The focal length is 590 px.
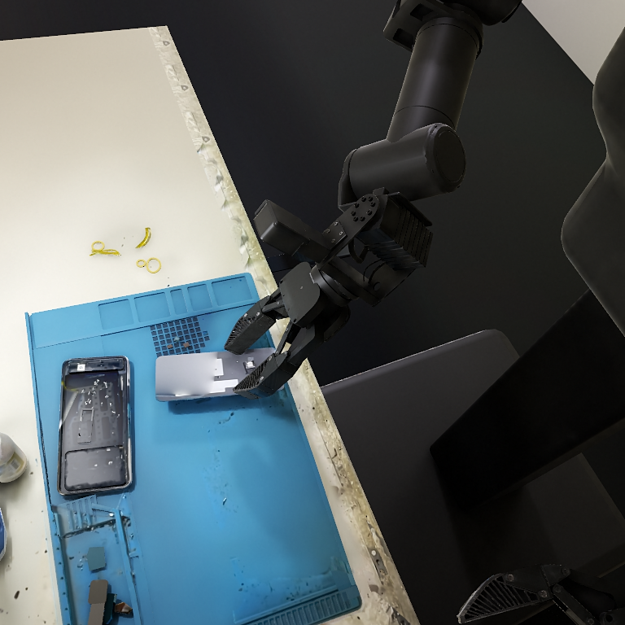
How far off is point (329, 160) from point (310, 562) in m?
1.581

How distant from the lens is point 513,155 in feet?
7.095

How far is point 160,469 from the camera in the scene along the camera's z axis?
664mm

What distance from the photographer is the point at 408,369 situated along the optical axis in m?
1.330

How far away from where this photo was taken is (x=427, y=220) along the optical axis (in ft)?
2.081

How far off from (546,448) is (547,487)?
0.421m

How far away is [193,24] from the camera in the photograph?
7.456 ft

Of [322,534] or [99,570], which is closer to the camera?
[99,570]

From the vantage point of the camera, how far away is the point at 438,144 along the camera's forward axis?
60.3 centimetres

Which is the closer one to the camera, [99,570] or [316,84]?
[99,570]

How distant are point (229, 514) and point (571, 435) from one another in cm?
48.6

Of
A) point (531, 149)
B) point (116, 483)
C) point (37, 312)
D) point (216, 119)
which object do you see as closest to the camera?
point (116, 483)

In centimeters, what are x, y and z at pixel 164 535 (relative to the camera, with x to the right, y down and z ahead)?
(-15.9, 24.0, 62.8)

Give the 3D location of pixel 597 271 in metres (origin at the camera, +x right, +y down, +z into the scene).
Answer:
(0.243, -0.035, 0.498)

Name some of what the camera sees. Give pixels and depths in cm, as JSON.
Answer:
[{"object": "small stepped block", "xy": [99, 589], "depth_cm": 58.7}]

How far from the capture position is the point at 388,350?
5.424ft

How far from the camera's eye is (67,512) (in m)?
0.623

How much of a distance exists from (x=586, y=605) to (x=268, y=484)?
35.2 cm
